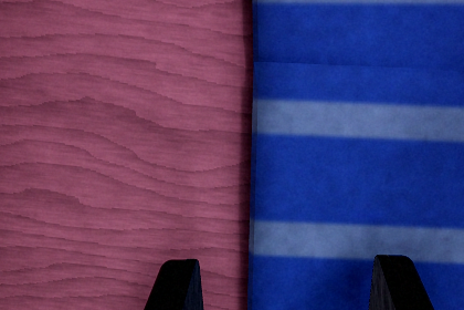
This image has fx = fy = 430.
Measured sideways from the fingers, the position of the point at [272, 85] is 0.3 cm to the left.
The TCP, moving up or down in the tool frame to center on the point at [272, 85], needs to go 3.6 cm up.
The three-part move needed to put the fingertips on the point at [191, 0] is 2.0 cm to the left, 5.1 cm up and 3.1 cm forward.
Relative to the end effector, the point at [81, 19] falls on the left.
Judging by the wrist camera, the tool tip reaches alignment with the point at [81, 19] by moving up.
In the gripper's forward direction, the gap from the tips to the point at [81, 19] measures 3.0 cm.
The approach-axis offset between the TCP and the point at [272, 85] is 1.9 cm.
